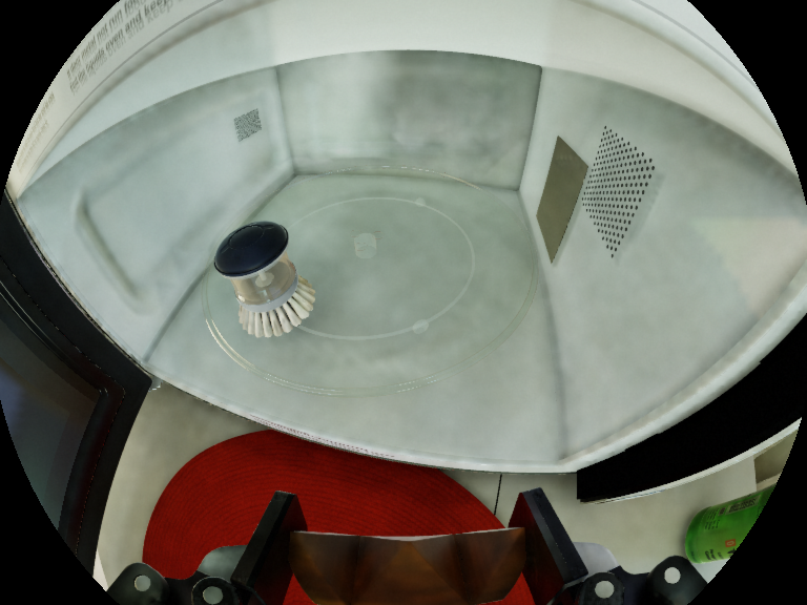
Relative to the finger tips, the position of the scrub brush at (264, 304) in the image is higher.
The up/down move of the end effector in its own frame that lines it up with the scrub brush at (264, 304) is 5.1 cm up.
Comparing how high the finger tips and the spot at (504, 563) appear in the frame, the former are higher.
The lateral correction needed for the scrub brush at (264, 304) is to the left.
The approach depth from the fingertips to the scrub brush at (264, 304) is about 11.6 cm.
